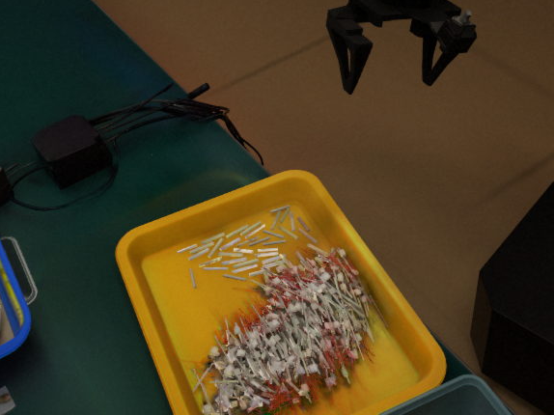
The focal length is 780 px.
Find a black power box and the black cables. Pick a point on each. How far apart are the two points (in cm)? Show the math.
Black power box: at (60, 151), depth ~ 103.2 cm
Black cables: at (203, 118), depth ~ 111.1 cm
Offset in the image plane ~ 18.8 cm
Depth offset = 111.1 - 103.2 = 7.9 cm
Total distance = sqrt(offset in the image plane**2 + depth offset**2) = sqrt(18.8**2 + 7.9**2) = 20.4 cm
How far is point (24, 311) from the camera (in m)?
0.812
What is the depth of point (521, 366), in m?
1.440
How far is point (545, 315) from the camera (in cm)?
139.0
